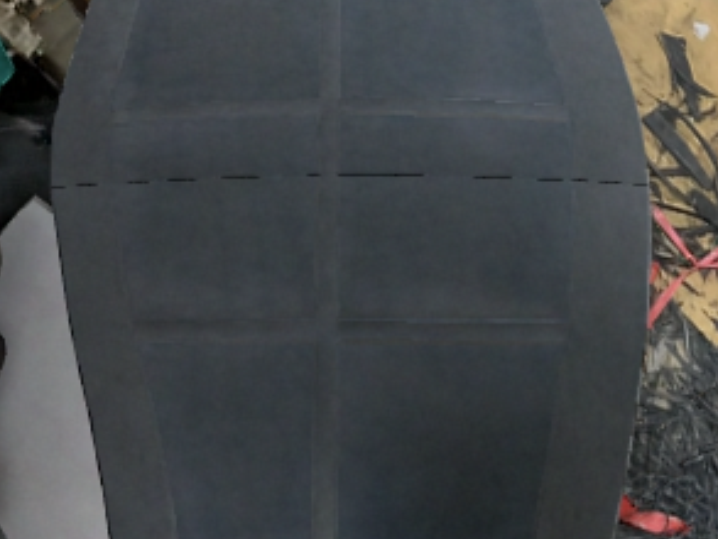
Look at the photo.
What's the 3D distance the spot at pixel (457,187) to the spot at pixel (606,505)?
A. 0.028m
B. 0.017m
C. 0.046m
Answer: C. 0.046m
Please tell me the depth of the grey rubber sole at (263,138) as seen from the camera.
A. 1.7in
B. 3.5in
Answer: B. 3.5in
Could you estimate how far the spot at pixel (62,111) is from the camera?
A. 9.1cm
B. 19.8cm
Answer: A. 9.1cm
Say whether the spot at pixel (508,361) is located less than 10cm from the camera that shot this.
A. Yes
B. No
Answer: A. Yes
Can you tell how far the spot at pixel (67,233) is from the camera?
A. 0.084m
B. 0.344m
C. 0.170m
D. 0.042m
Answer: A. 0.084m
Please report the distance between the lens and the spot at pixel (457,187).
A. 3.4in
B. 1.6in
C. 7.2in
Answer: A. 3.4in
